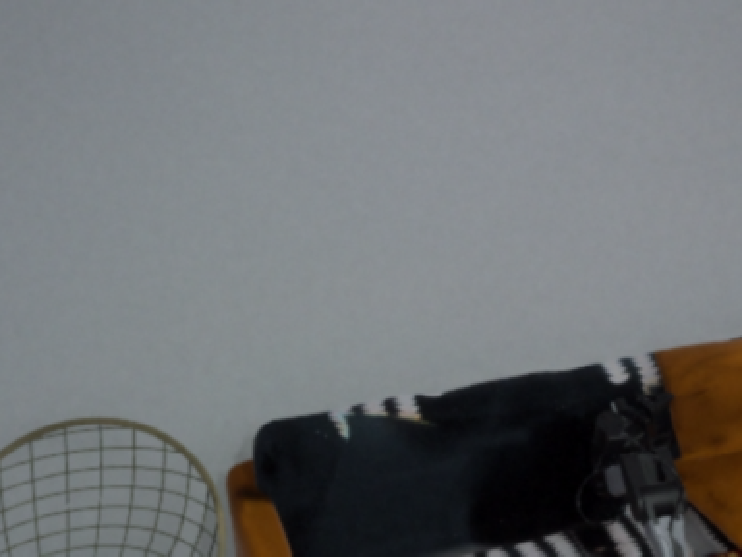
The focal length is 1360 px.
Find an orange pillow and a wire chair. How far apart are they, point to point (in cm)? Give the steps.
Orange pillow: at (717, 412), depth ≈ 270.3 cm
Wire chair: at (84, 420), depth ≈ 269.7 cm
Difference in the image plane ≈ 126.2 cm
Depth difference = 270.3 − 269.7 = 0.6 cm
Straight-line distance = √(difference in the image plane² + depth difference²) = √(126.2² + 0.6²) = 126.2 cm
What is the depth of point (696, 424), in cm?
270.9
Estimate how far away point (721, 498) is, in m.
2.771
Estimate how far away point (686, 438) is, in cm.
269.8
